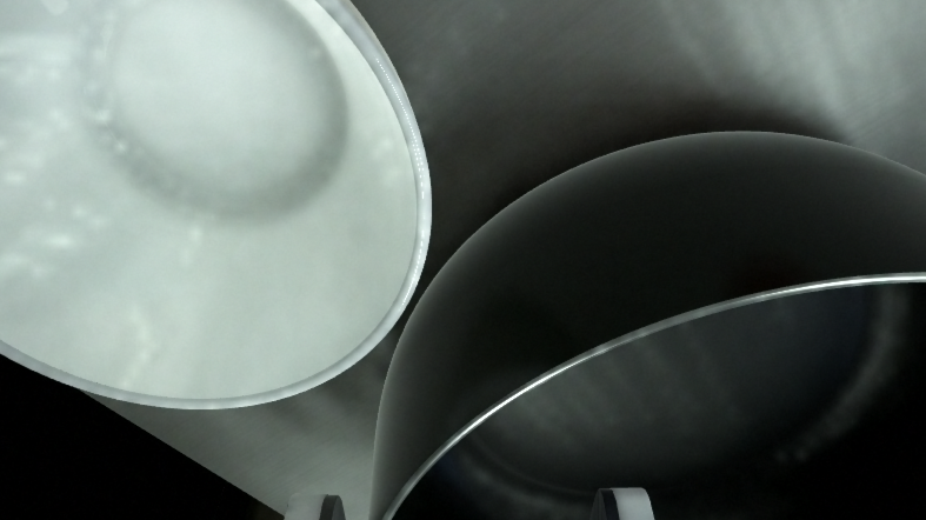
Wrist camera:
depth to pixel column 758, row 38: 20.3 cm.
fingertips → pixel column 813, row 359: 24.4 cm.
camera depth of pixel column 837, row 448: 31.2 cm.
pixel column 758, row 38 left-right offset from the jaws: 9.3 cm right.
